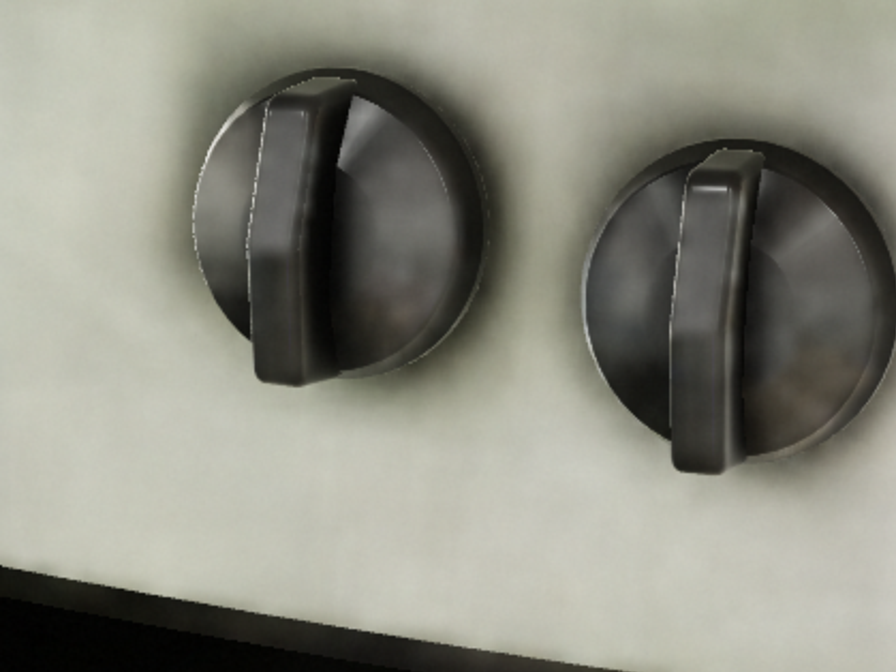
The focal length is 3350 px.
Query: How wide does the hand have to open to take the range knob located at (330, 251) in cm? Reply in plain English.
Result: The physical width of the range knob located at (330, 251) comes out to 5.1 centimetres.
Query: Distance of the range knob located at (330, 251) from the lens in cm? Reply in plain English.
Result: The camera is separated from the range knob located at (330, 251) by 55.7 centimetres.
